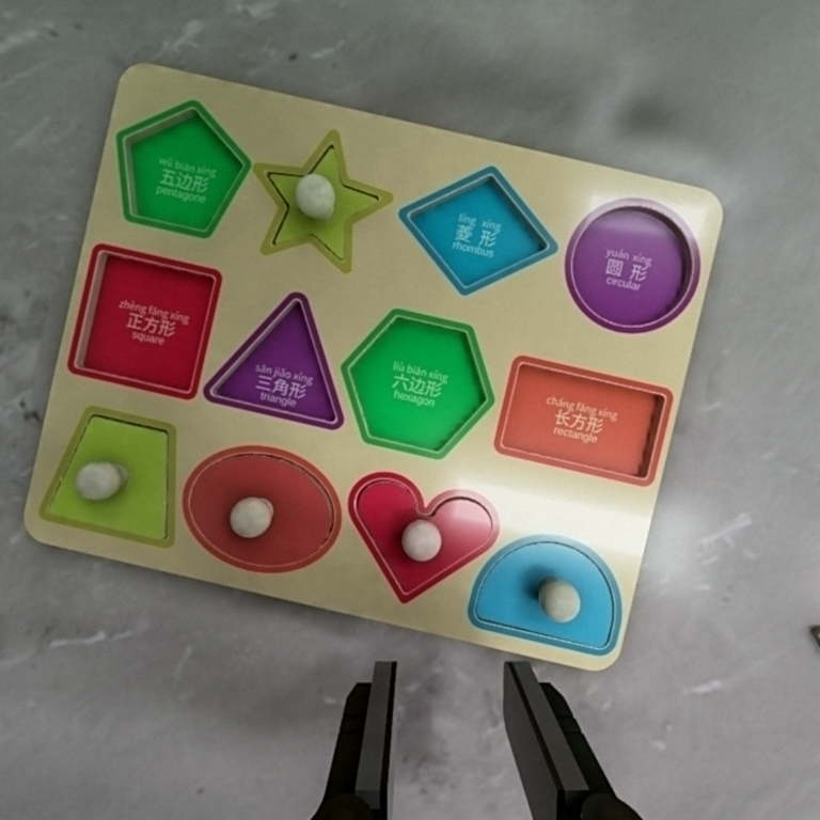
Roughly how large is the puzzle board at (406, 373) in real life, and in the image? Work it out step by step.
Physical size ≈ 22.6 cm
Endpoints: (71, 296), (671, 435)
Size in the image = √((671 − 71)² + (435 − 296)²) = 616 px
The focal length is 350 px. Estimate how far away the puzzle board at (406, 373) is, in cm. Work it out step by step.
Distance from the camera = focal length × physical size / size in the image = 350 × 22.6 / 616 = 12.8 cm
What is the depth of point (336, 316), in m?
0.13
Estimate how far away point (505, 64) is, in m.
0.13
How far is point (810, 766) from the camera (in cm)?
13.5
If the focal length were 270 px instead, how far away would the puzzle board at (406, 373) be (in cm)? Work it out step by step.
Distance from the camera = focal length × physical size / size in the image = 270 × 22.6 / 616 = 9.9 cm
